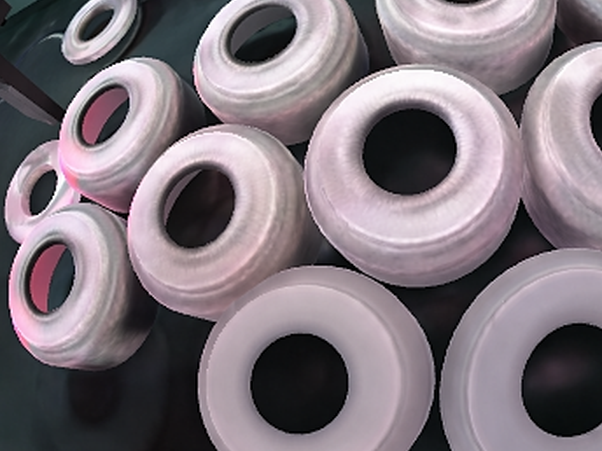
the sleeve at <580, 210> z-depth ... 11.0 centimeters
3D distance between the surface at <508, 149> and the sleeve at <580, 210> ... 2.7 centimeters
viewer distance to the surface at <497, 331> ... 10.6 centimeters
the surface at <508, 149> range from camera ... 12.1 centimeters
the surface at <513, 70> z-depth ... 13.9 centimeters
